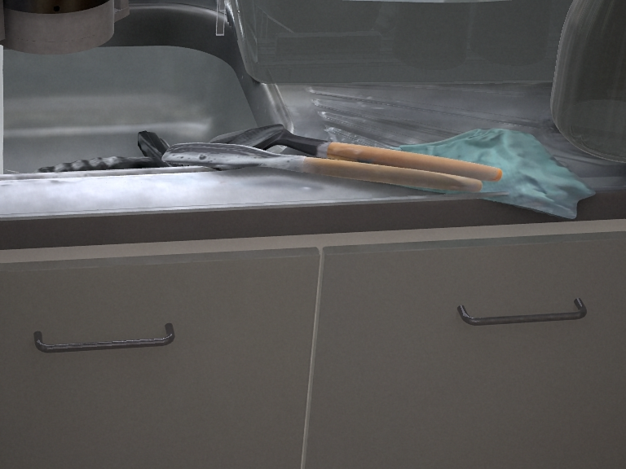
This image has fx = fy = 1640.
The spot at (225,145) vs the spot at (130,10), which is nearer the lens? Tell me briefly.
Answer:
The spot at (225,145).
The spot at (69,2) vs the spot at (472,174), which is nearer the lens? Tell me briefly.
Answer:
The spot at (69,2).
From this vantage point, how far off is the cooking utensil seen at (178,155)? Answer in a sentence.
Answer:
It's 1.52 m away.
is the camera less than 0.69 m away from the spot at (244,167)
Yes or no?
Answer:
no
